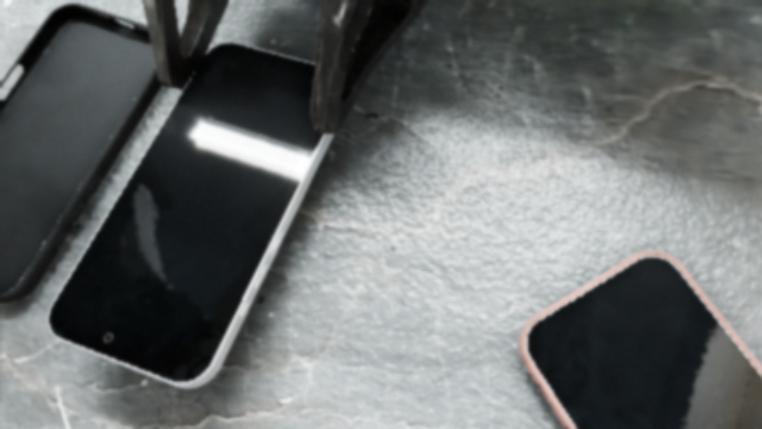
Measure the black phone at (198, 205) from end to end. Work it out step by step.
Physical span ≈ 14.6 cm
Edges: (121, 365), (273, 52)
Span in pixels = √((273 - 121)² + (365 - 52)²) = 348 px
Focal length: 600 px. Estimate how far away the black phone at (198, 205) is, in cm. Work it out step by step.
Distance from the camera = focal length · physical span / span in pixels = 600 · 14.6 / 348 = 25.2 cm
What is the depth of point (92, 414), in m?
0.253
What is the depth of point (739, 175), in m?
0.259
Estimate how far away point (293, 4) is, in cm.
31.0
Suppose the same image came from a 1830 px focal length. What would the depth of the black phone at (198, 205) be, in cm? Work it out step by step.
Distance from the camera = focal length · physical span / span in pixels = 1830 · 14.6 / 348 = 76.8 cm
